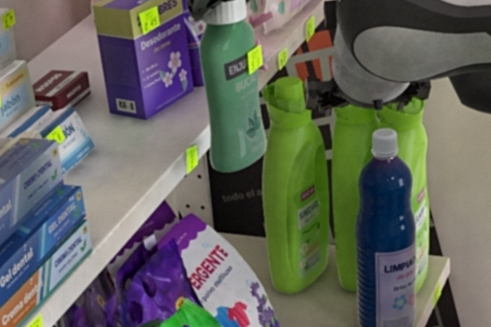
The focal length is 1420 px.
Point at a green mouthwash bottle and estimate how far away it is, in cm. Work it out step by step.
Location: (226, 108)
Edges: (227, 24), (242, 168)
Size in pixels = sqrt((242 - 227)^2 + (168 - 24)^2) = 145 px
True size ≈ 14.4 cm
Distance from the camera = focal length * true size / size in pixels = 1420 * 14.4 / 145 = 141.0 cm
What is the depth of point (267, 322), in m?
1.812
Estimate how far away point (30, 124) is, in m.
1.419
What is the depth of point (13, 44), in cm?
144.1
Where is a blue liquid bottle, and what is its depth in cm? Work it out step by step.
Location: (382, 215)
Edges: (355, 242), (415, 242)
Size in pixels = 415 - 355 = 60 px
True size ≈ 7.5 cm
Distance from the camera = focal length * true size / size in pixels = 1420 * 7.5 / 60 = 177.5 cm
